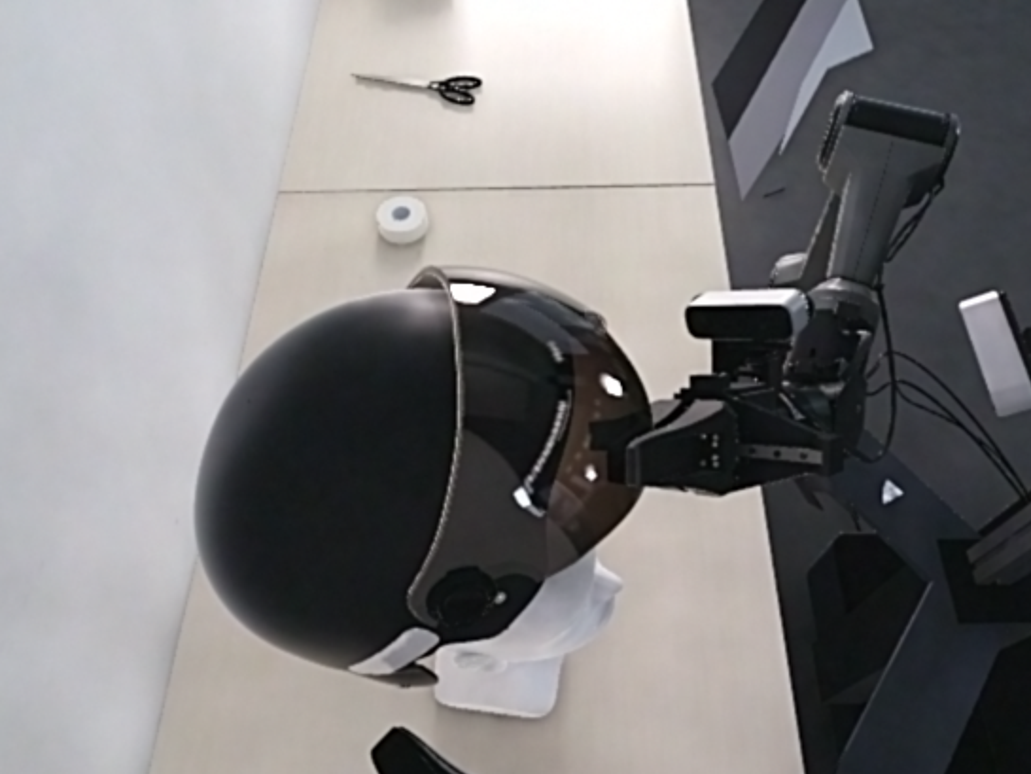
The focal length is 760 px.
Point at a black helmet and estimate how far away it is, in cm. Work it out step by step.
Location: (447, 424)
Edges: (242, 624), (584, 303)
Span in the image = √((584 - 242)² + (624 - 303)²) = 469 px
Physical span ≈ 24.5 cm
Depth = focal length · physical span / span in the image = 760 · 24.5 / 469 = 39.7 cm
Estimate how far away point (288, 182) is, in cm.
121.2
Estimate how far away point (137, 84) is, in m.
0.798
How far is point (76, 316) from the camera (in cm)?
69.1
